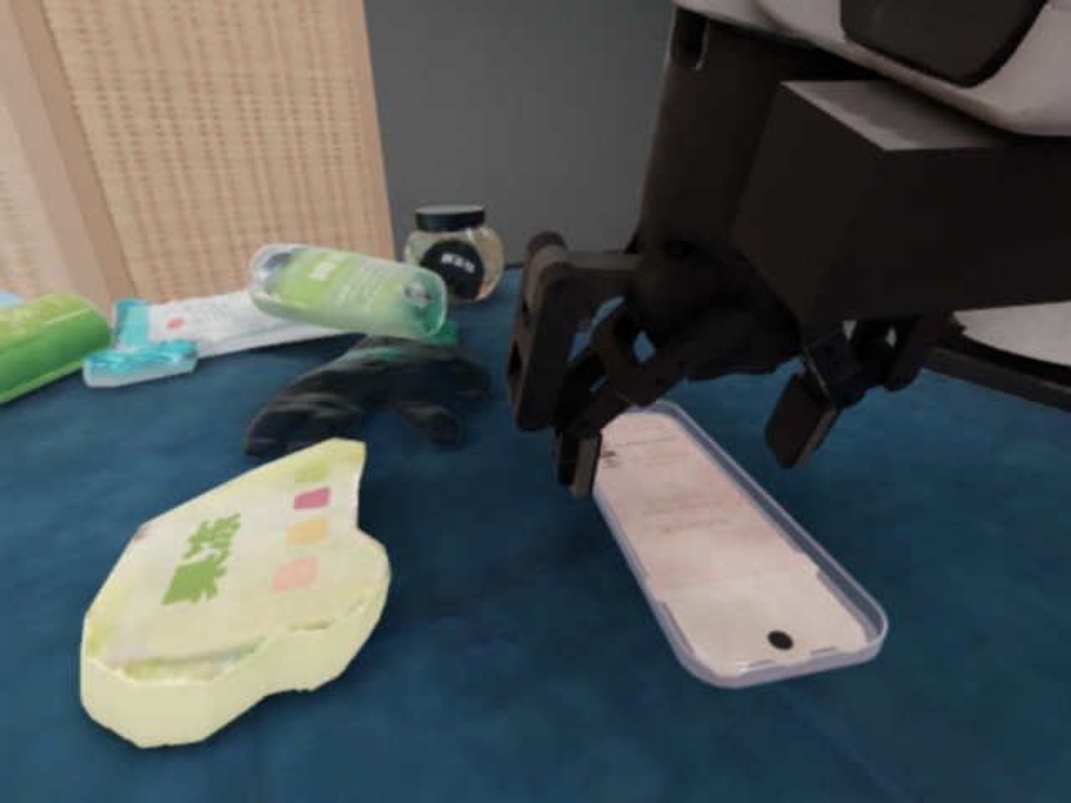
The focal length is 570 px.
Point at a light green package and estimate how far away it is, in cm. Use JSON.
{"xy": [163, 619], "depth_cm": 16.5}
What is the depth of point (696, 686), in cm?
16.8
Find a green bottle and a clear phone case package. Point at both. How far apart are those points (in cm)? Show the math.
Green bottle: pixel (394, 295), depth ≈ 37.8 cm
Clear phone case package: pixel (795, 608), depth ≈ 18.0 cm
Gap in the image plane ≈ 22.2 cm
Depth gap = 37.8 - 18.0 = 19.8 cm
Straight-line distance = √(gap in the image plane² + depth gap²) = √(22.2² + 19.8²) = 29.7 cm
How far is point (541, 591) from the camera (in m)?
0.204
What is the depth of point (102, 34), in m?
0.789
